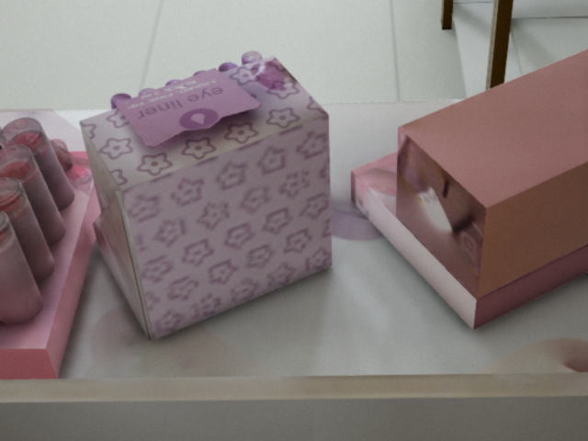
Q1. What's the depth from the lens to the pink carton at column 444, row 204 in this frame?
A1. 580 millimeters.

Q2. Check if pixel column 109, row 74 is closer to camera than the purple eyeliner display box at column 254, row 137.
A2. No.

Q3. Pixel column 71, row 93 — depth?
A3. 2546 millimeters.

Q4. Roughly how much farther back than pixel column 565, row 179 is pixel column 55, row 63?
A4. 2085 millimeters.

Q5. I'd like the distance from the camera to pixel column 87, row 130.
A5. 567 millimeters.

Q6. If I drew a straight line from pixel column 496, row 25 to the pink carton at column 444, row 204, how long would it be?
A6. 1190 millimeters.

